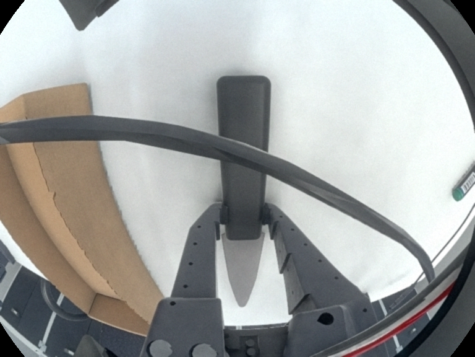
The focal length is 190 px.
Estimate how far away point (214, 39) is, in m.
0.06
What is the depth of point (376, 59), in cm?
6.5
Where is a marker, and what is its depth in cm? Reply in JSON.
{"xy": [453, 195], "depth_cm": 11.4}
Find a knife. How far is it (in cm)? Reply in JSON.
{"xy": [248, 204], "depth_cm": 9.5}
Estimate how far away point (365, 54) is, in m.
0.06
